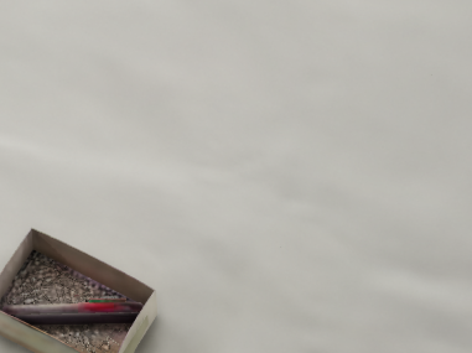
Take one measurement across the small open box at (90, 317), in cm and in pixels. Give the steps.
Actual span ~ 15.0 cm
Edges: (1, 272), (139, 342)
Apparent span = sqrt((139 - 1)**2 + (342 - 272)**2) = 155 px
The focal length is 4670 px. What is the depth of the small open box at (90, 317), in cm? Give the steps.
Depth = focal length * actual span / apparent span = 4670 * 15.0 / 155 = 451.9 cm
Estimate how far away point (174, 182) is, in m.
4.548
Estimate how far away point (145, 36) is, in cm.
462.0
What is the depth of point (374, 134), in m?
4.556
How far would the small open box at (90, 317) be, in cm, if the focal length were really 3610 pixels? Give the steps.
Depth = focal length * actual span / apparent span = 3610 * 15.0 / 155 = 349.4 cm
